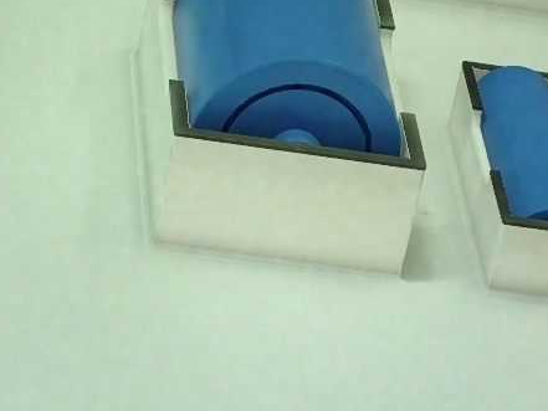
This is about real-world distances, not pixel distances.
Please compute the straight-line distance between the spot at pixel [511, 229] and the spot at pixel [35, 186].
74 millimetres
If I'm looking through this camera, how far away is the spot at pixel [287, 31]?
541 millimetres
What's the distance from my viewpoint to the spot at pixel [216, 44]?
547 millimetres
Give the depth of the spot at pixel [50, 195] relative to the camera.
550 millimetres
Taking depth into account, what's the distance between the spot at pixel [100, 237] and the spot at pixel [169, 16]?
50 millimetres
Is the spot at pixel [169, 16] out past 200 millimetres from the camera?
yes
